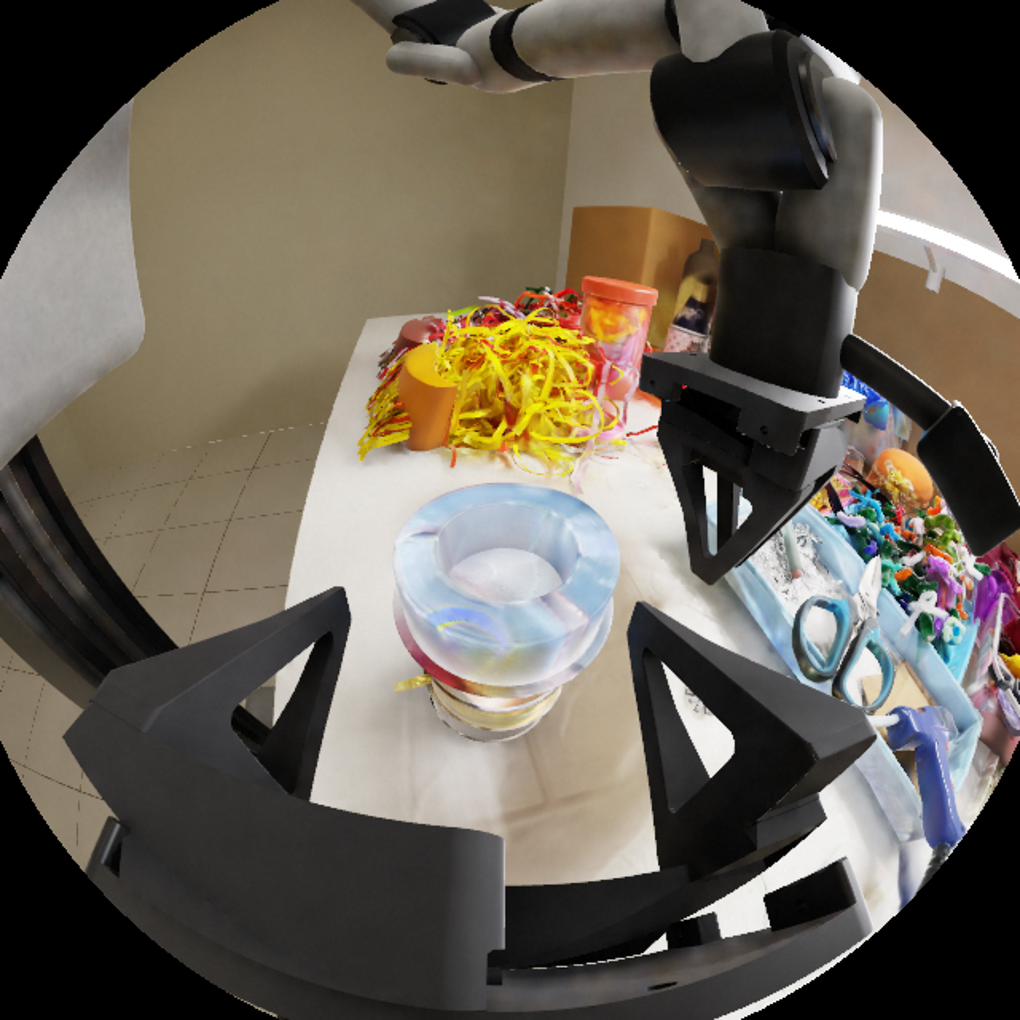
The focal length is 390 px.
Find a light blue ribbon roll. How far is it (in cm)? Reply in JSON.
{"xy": [507, 593], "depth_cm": 14.9}
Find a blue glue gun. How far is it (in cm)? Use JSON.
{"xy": [890, 722], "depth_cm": 12.7}
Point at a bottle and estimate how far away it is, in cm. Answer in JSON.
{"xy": [692, 311], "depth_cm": 60.7}
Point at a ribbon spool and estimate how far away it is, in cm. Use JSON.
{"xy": [490, 721], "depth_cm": 14.8}
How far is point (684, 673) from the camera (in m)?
0.08
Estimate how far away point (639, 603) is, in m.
0.11
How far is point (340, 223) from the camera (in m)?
1.32
